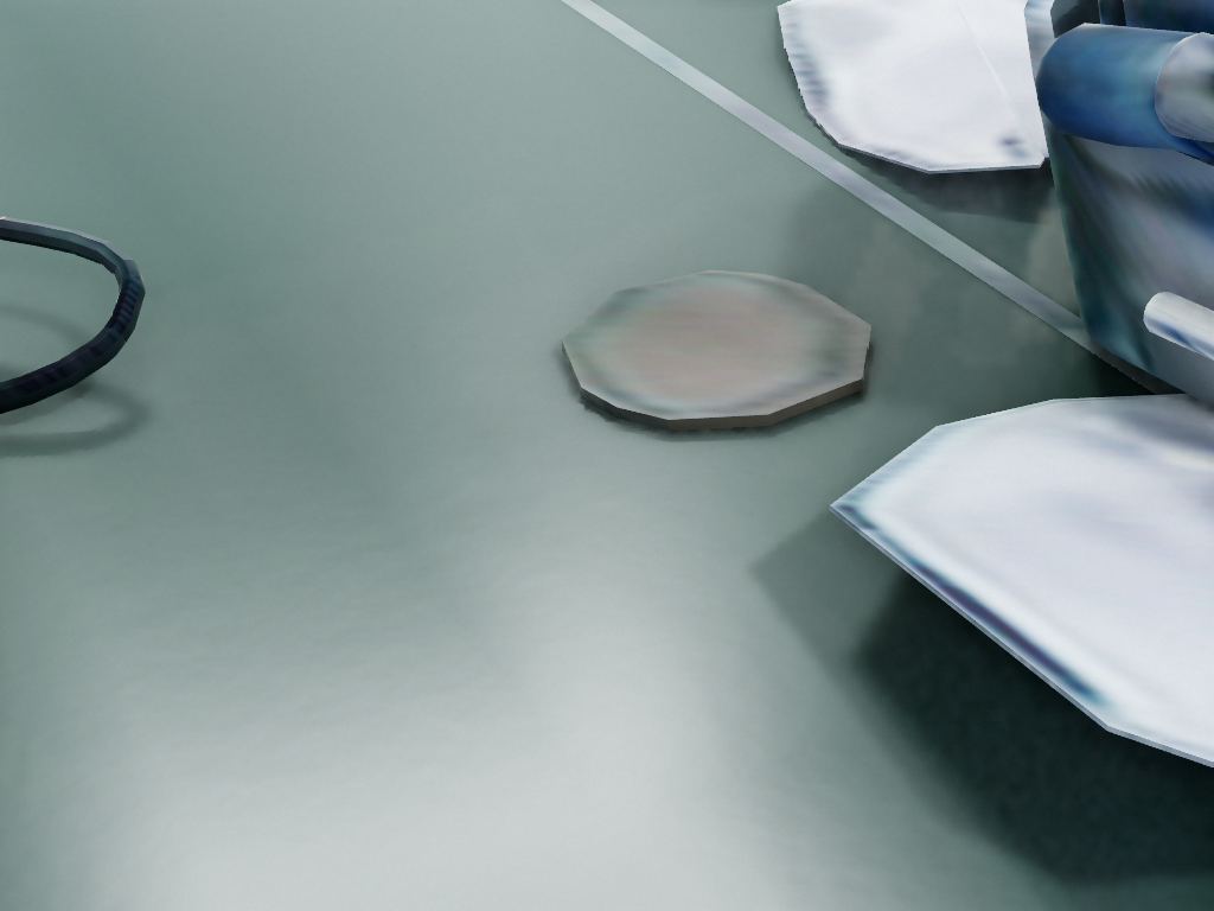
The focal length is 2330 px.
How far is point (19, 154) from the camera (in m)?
0.45
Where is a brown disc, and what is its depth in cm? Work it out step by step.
Location: (716, 344)
Edges: (565, 357), (870, 341)
Apparent span = sqrt((870 - 565)^2 + (357 - 341)^2) = 305 px
Real span ≈ 4.7 cm
Distance from the camera = focal length * real span / apparent span = 2330 * 4.7 / 305 = 35.9 cm
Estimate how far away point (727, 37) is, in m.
0.49
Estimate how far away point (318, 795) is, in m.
0.28
